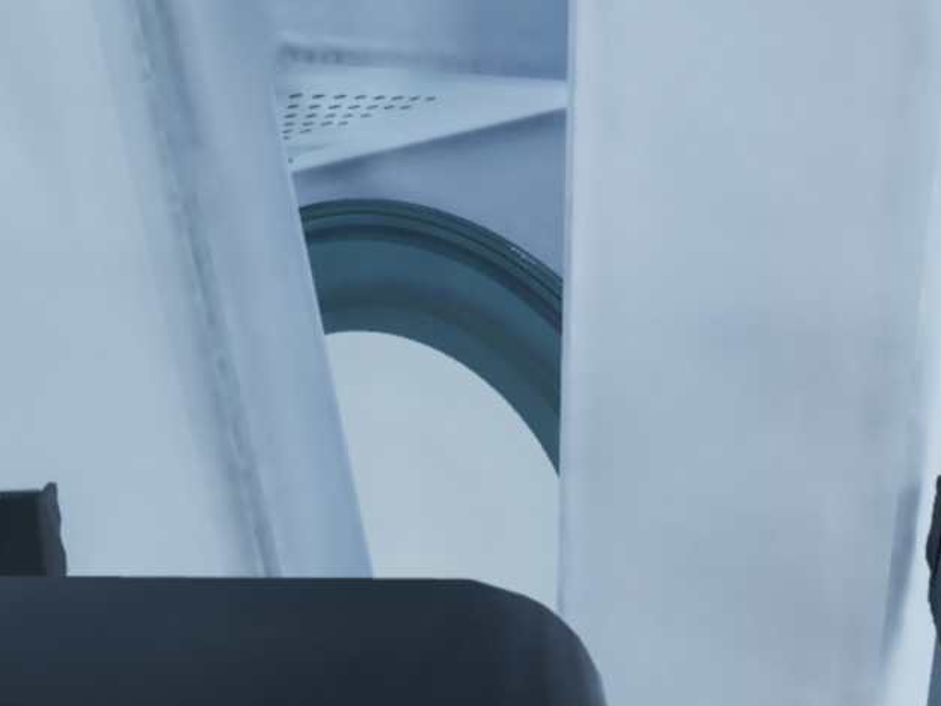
The TCP reaches the spot at (76,147) after a tool-frame translation of 2.1 inches to the left, 1.6 inches up and 1.4 inches forward.
The fingertips would come level with the spot at (210,513) after a forward move of 1.0 inches.
